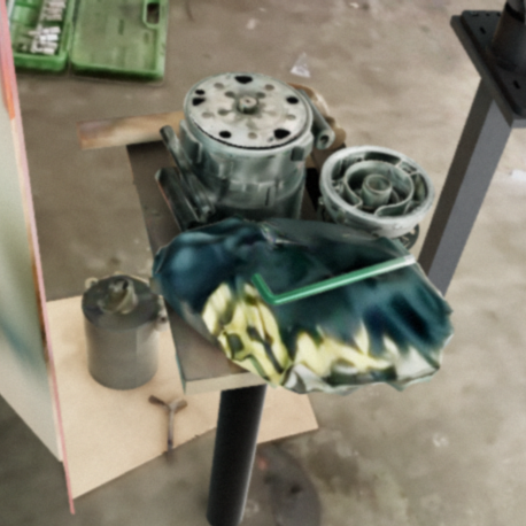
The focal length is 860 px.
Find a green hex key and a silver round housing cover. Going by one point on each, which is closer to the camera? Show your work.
Green hex key: at (350, 277), depth ~ 68.0 cm
Silver round housing cover: at (373, 182), depth ~ 81.7 cm
Compare the depths: 68.0 < 81.7
Answer: green hex key
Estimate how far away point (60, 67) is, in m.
1.801
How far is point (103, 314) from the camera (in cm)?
123.6
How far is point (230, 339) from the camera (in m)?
0.694
